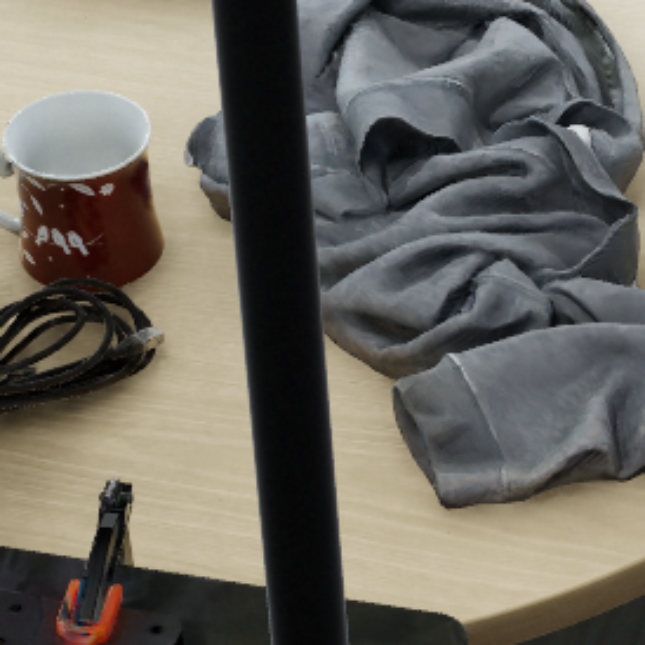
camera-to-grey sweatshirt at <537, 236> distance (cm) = 280
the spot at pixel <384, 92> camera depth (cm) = 286
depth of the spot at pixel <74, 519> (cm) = 273
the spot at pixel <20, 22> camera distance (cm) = 313
